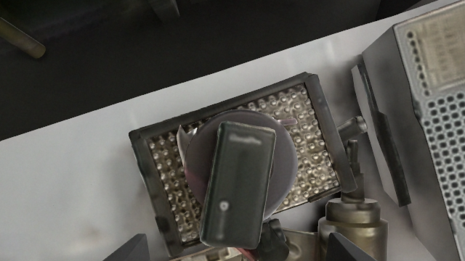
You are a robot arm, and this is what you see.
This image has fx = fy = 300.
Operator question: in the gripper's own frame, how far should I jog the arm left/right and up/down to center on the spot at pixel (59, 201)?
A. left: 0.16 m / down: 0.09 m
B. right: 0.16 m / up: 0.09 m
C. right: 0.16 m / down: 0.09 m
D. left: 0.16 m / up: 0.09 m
A. left: 0.16 m / down: 0.09 m
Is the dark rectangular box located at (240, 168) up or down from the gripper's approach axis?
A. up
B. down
B. down
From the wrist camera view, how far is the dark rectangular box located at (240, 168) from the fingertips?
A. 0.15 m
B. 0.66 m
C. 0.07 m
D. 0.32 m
C. 0.07 m
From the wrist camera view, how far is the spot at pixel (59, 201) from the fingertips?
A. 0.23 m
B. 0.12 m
A. 0.23 m
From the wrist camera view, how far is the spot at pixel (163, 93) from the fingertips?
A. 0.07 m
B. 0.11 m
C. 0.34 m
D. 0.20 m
D. 0.20 m
